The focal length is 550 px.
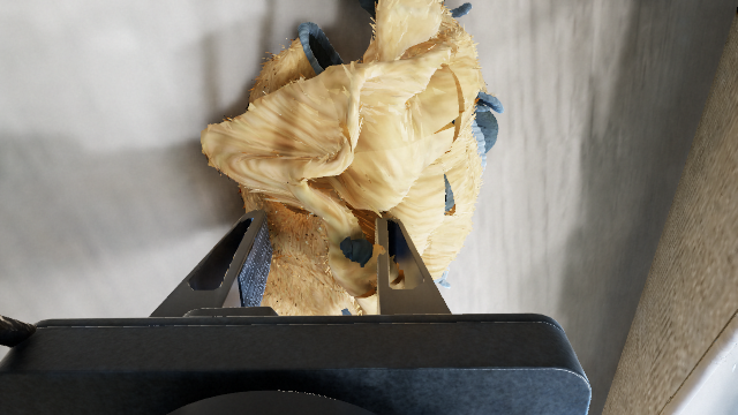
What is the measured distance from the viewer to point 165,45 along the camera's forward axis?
159 mm

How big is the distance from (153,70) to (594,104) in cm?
27.0

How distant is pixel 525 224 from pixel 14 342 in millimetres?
282

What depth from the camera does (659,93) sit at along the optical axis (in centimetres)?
39.4

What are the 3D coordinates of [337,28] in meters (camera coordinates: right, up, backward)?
(-0.011, 0.064, -0.195)

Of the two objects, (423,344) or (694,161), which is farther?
(694,161)

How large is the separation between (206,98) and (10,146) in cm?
5.5

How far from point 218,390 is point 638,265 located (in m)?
0.481

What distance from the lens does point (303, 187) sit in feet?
0.483

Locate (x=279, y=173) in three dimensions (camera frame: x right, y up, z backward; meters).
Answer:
(-0.025, 0.009, -0.151)

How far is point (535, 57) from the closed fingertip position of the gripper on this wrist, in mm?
164

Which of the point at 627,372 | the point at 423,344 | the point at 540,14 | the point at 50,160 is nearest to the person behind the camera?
the point at 423,344

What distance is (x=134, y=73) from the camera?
0.156 m

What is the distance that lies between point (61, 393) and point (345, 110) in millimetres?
89

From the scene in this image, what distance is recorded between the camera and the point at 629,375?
1.394 ft

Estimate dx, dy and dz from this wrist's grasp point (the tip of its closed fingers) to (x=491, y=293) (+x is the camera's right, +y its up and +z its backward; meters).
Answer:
(0.091, -0.040, -0.149)

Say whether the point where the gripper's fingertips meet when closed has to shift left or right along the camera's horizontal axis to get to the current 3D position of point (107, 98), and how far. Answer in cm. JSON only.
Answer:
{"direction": "left", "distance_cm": 5.7}

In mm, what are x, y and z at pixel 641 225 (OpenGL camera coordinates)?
(232, -15, -465)

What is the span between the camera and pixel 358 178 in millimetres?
158

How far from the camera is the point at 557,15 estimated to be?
11.02 inches

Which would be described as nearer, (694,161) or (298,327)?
(298,327)

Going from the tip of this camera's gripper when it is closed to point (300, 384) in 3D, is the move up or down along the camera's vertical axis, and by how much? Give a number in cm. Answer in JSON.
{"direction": "down", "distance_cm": 1.8}

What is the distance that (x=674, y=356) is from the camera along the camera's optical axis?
0.340m

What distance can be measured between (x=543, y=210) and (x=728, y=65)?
0.518ft

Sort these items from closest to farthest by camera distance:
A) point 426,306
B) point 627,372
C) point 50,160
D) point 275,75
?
point 426,306 < point 50,160 < point 275,75 < point 627,372

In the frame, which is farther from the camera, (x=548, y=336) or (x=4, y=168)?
(x=4, y=168)

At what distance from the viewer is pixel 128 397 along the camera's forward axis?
0.321ft
